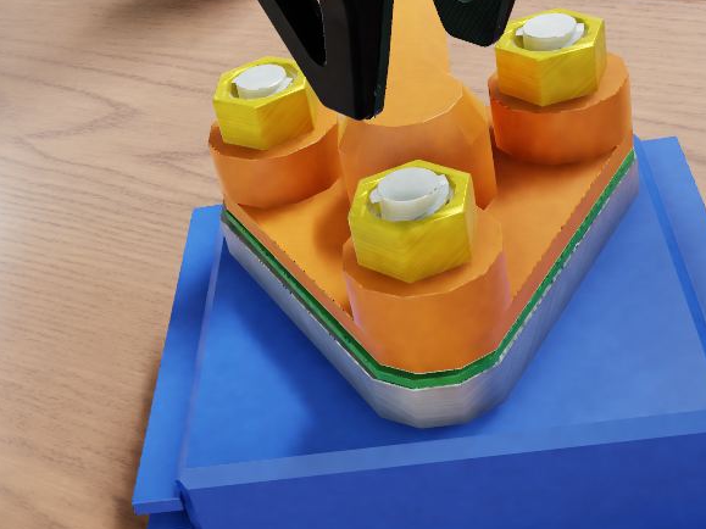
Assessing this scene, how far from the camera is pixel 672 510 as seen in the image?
1.079ft

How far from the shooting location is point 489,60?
606mm

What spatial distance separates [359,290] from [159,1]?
1.598 ft

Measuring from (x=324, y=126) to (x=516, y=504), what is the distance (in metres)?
0.130

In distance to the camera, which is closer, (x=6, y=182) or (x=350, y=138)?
(x=350, y=138)

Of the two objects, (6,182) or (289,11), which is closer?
(289,11)

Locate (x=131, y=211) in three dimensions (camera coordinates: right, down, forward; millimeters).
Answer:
(-103, -25, 554)

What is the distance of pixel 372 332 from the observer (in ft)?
1.035

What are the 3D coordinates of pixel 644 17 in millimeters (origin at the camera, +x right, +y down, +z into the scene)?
(146, -124, 612)

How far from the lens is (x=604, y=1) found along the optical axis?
2.080 feet

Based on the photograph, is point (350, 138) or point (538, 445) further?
point (350, 138)

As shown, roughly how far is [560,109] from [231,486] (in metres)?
0.146

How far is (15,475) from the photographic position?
424 mm

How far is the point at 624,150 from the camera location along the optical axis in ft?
1.235

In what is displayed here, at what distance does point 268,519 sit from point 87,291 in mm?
204

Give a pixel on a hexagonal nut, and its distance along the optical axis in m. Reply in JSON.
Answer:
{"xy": [388, 246], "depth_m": 0.301}

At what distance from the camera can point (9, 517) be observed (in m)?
0.408

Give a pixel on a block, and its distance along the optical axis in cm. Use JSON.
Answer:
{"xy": [594, 406], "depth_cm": 32.0}

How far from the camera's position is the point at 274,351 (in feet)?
1.185
